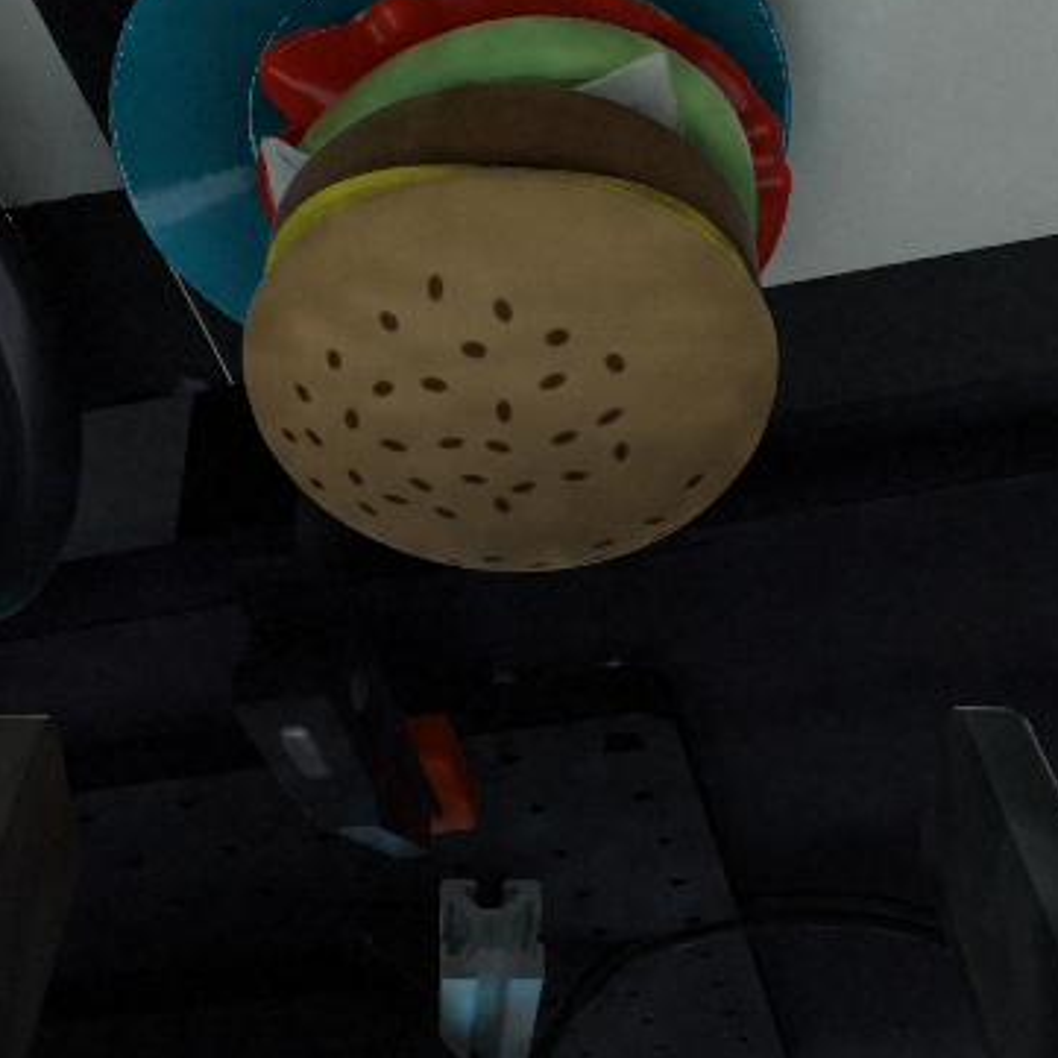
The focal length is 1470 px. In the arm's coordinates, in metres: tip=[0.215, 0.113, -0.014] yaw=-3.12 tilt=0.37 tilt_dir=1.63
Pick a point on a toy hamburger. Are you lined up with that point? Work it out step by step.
Toy hamburger: at (540, 127)
Spot straight below the gripper: (492, 463)
Offset right in the image ≈ 0.006 m
Offset up in the image ≈ 0.028 m
Image right, in the arm's axes = (cos(yaw), sin(yaw)) = (cos(-3.12), sin(-3.12)) = (-1.000, -0.022)
Image up, in the arm's axes = (-sin(yaw), cos(yaw)) = (0.022, -1.000)
Move = offset right * image right + offset up * image up = 0.006 * (-1.000, -0.022) + 0.028 * (0.022, -1.000) = (-0.005, -0.028) m
New position = tip + move = (0.215, 0.113) + (-0.005, -0.028) = (0.210, 0.085) m
Length of the move = sqrt((-0.005)^2 + (-0.028)^2) = 0.028 m
Lined up (within 0.02 m)? 0.028 >= 0.02, so no
